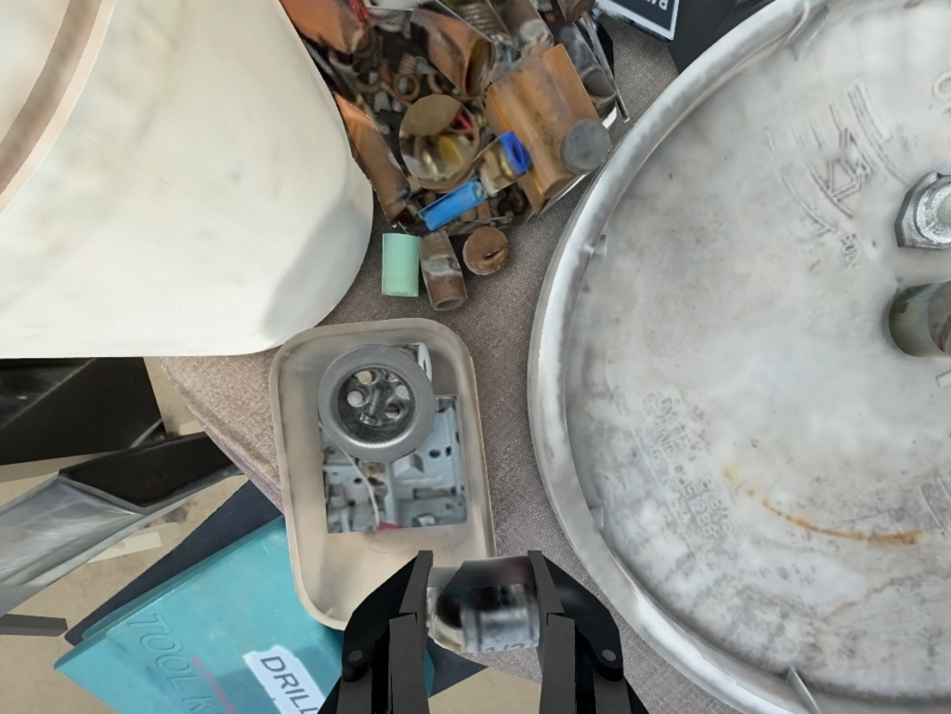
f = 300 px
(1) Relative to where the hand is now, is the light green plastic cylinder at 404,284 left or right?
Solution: Left.
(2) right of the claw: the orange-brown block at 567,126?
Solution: Yes.
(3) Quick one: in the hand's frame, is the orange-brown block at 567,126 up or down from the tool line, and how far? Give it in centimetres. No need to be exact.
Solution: Up by 22 centimetres.
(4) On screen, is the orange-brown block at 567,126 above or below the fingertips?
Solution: Above.
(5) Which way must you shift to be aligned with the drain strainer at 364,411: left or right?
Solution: Left.
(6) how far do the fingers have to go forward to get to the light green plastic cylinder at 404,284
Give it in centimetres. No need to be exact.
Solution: Roughly 3 centimetres.
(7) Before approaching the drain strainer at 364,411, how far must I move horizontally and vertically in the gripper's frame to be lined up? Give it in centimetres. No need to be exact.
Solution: Left by 6 centimetres and up by 7 centimetres.
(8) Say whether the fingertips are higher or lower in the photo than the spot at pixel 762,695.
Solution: Higher.
